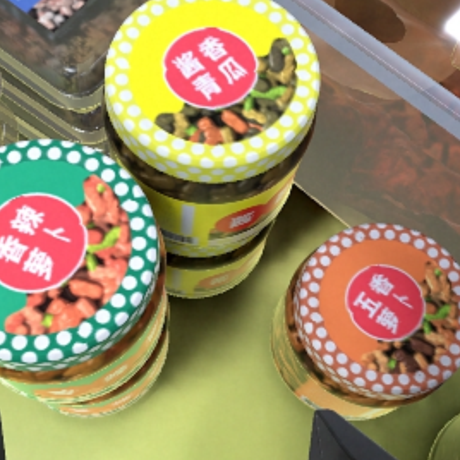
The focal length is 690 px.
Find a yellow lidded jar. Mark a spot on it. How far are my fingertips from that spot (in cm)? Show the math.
Where the fingertips would meet: at (156, 438), depth ≈ 11.5 cm
Yellow lidded jar: at (229, 112), depth ≈ 29.9 cm
Ahead = object depth - fingertip depth = 29.9 - 11.5 = 18.4 cm
Right of the fingertips ≈ 2.9 cm
Down from the fingertips ≈ -8.9 cm
Straight-line distance = √(ahead² + right² + down²) = √(18.4² + 2.9² + (-8.9)²) = 20.6 cm
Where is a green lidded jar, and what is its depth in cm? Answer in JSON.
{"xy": [127, 356], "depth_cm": 30.4}
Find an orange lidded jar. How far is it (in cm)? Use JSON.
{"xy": [342, 402], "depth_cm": 39.5}
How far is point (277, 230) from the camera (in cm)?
49.6
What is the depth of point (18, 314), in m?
0.27
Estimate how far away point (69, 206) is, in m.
0.28
